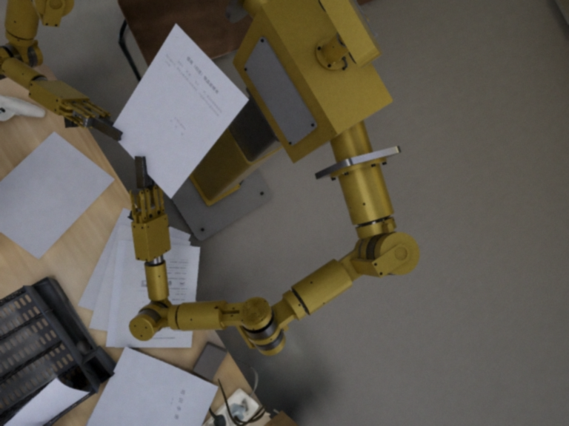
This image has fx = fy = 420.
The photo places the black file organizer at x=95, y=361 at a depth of 1.16 meters.
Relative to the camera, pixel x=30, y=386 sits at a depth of 1.10 meters.
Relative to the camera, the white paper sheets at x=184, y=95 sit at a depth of 0.87 meters.
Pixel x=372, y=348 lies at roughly 2.28 meters from the camera.
